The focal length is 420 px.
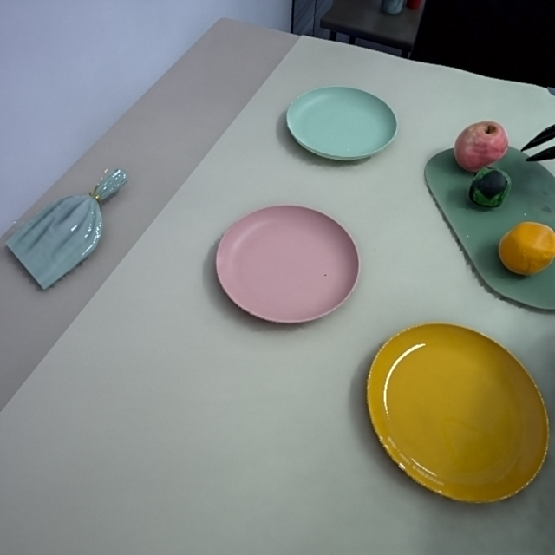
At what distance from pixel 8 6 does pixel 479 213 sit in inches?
26.64

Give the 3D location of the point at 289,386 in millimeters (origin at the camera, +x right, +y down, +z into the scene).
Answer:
(14, 126, 489)

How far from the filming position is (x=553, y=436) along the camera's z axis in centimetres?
46.3

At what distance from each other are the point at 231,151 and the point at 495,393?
52.4 centimetres

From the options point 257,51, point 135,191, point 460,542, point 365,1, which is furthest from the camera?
point 365,1

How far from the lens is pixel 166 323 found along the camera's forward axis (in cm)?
53.0

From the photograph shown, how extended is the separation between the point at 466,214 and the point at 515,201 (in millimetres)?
85

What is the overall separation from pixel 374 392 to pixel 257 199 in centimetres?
33.4

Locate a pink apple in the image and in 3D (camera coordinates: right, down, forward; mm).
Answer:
[473,147], at (296, -195, 635)

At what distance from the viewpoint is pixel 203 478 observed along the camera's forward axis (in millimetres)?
435

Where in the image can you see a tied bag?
[47, 256]

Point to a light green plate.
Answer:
(310, 119)

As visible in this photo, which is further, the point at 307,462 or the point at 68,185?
the point at 68,185

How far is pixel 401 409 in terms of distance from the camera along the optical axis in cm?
47.1

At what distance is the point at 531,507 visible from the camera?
1.395 ft

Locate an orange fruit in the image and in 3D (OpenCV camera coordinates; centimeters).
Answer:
[532,243], at (31.9, -4.3, 52.7)

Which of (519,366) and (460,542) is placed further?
(519,366)

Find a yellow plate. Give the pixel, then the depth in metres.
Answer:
(464, 440), 0.455 metres

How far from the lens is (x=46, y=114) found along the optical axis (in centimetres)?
60.9

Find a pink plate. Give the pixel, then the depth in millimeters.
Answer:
(259, 257), 582 millimeters

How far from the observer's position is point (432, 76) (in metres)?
0.833

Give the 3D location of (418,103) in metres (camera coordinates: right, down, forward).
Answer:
(0.263, -0.324, 0.786)

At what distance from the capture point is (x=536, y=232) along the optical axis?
0.533 metres
